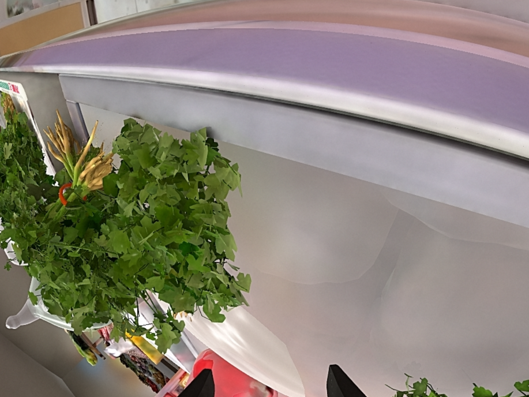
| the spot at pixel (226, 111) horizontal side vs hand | Left. |
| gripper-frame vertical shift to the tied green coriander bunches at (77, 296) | 75 mm down. |
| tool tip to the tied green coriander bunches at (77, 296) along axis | 135 mm. |
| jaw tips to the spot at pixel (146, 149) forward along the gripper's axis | 104 mm. |
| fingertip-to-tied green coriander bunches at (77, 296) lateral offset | 201 mm left. |
